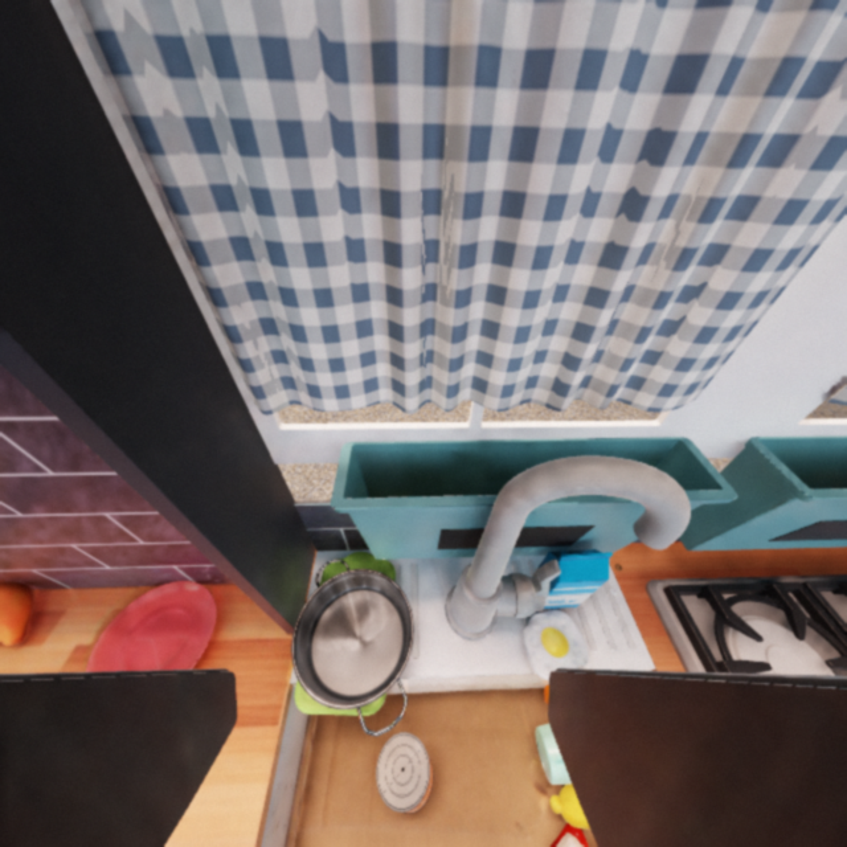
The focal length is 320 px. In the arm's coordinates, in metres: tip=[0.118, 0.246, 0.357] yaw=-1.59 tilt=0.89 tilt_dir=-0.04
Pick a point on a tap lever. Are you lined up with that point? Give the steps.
Tap lever: at (532, 593)
Where the gripper would land if lowered vertically: (408, 736)
Error right in the image: about 0.103 m
Error up in the image: about 0.084 m
Image right, in the arm's axes = (cos(yaw), sin(yaw)) = (cos(-1.59), sin(-1.59)) = (-0.019, -1.000)
Image up, in the arm's axes = (-sin(yaw), cos(yaw)) = (1.000, -0.019)
Move = error right * image right + error up * image up = 0.103 * (-0.019, -1.000) + 0.084 * (1.000, -0.019) = (0.082, -0.105) m
Target = tip + move = (0.118, 0.246) + (0.082, -0.105) = (0.200, 0.141) m
Distance to move = sqrt(0.082^2 + (-0.105)^2) = 0.133 m
Lined up (within 0.02 m)? 0.133 >= 0.02, so no
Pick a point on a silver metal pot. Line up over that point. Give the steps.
Silver metal pot: at (369, 618)
Where the gripper would land if lowered vertically: (408, 736)
Error right in the image: about -0.037 m
Error up in the image: about 0.077 m
Image right, in the arm's axes = (cos(yaw), sin(yaw)) = (cos(-1.59), sin(-1.59)) = (-0.019, -1.000)
Image up, in the arm's axes = (-sin(yaw), cos(yaw)) = (1.000, -0.019)
Move = error right * image right + error up * image up = -0.037 * (-0.019, -1.000) + 0.077 * (1.000, -0.019) = (0.078, 0.036) m
Target = tip + move = (0.118, 0.246) + (0.078, 0.036) = (0.196, 0.282) m
Distance to move = sqrt(0.078^2 + 0.036^2) = 0.086 m
Lined up before moving (within 0.02 m)? 0.086 >= 0.02, so no
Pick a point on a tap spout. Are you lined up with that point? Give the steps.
Tap spout: at (482, 580)
Where the gripper would land if lowered vertically: (408, 736)
Error right in the image: about 0.053 m
Error up in the image: about 0.078 m
Image right, in the arm's axes = (cos(yaw), sin(yaw)) = (cos(-1.59), sin(-1.59)) = (-0.019, -1.000)
Image up, in the arm's axes = (-sin(yaw), cos(yaw)) = (1.000, -0.019)
Move = error right * image right + error up * image up = 0.053 * (-0.019, -1.000) + 0.078 * (1.000, -0.019) = (0.077, -0.054) m
Target = tip + move = (0.118, 0.246) + (0.077, -0.054) = (0.195, 0.192) m
Distance to move = sqrt(0.077^2 + (-0.054)^2) = 0.094 m
Lined up (within 0.02 m)? 0.094 >= 0.02, so no
